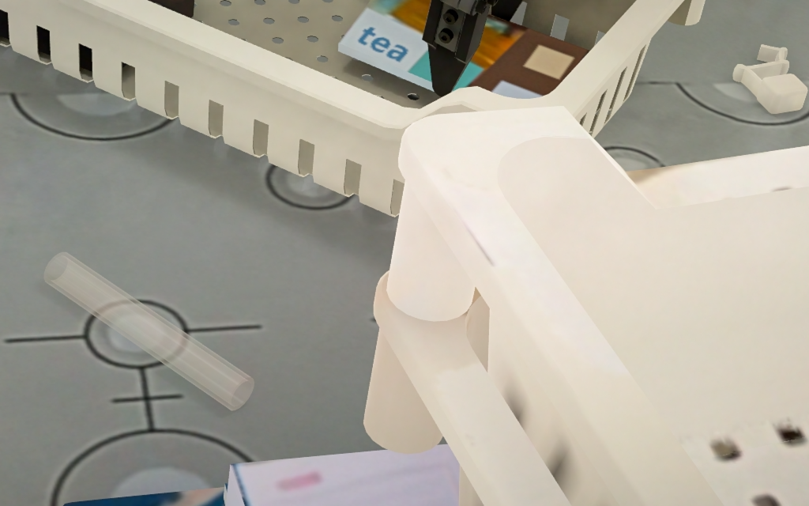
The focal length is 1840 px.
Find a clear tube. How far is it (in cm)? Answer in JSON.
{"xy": [146, 333], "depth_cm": 62.6}
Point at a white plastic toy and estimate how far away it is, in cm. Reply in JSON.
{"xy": [774, 90], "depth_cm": 80.3}
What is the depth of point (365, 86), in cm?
78.1
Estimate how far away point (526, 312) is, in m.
0.320
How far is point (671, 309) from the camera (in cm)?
40.6
